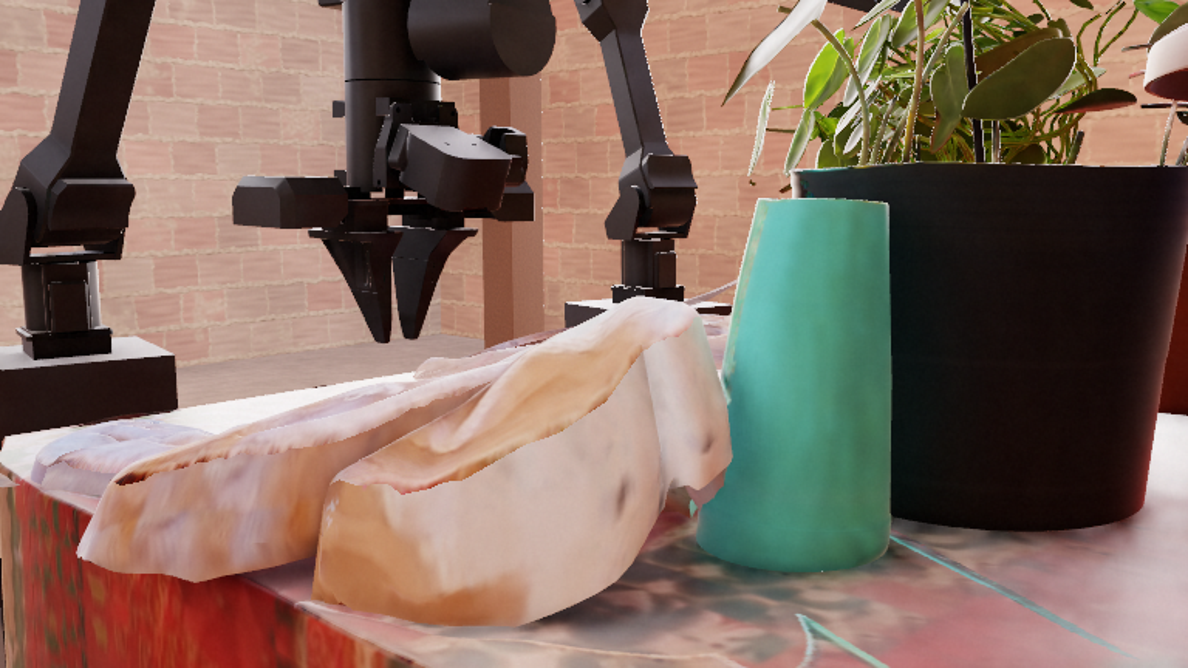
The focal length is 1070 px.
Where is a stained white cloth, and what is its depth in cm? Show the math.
Position in the image: (429, 463)
Opposite edges: (112, 571), (728, 425)
Span in the image = √((728 - 112)² + (571 - 425)²) = 633 px
True span ≈ 21.8 cm
Depth = focal length × true span / span in the image = 1070 × 21.8 / 633 = 36.8 cm
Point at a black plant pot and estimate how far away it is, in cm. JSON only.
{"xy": [1065, 300], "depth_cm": 38.8}
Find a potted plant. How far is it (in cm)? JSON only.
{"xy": [1126, 98], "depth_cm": 70.3}
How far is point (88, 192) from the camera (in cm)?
83.4
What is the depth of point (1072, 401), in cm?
39.8
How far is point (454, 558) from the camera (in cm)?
33.4
